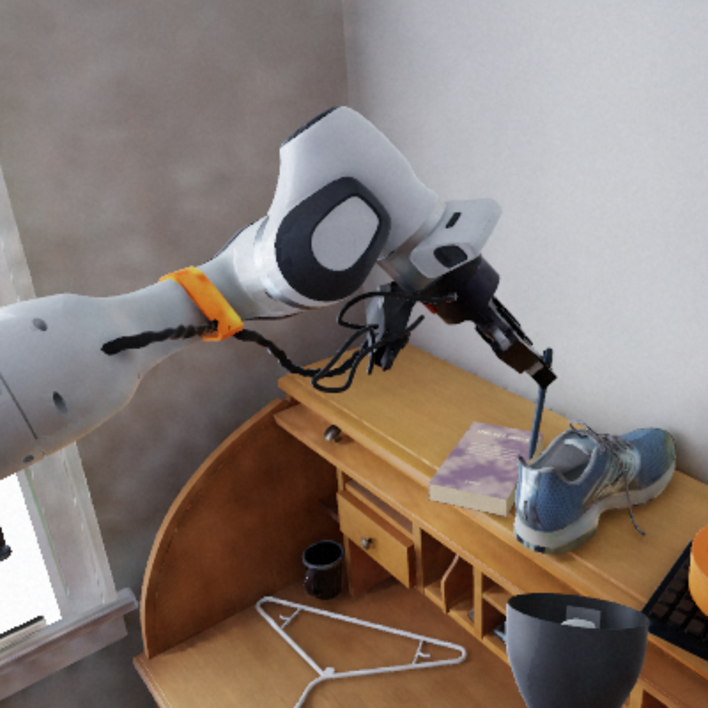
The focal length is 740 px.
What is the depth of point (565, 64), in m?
0.960
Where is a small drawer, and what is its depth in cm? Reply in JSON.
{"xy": [379, 540], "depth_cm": 122.2}
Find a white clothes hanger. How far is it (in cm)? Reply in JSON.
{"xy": [455, 661], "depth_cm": 124.9}
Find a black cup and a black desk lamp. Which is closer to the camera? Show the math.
Black cup: at (319, 570), depth ≈ 135.1 cm
Black desk lamp: at (567, 666), depth ≈ 60.6 cm
Depths: 60.6 < 135.1
Answer: black desk lamp
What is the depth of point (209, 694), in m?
1.204
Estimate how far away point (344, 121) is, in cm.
64.2
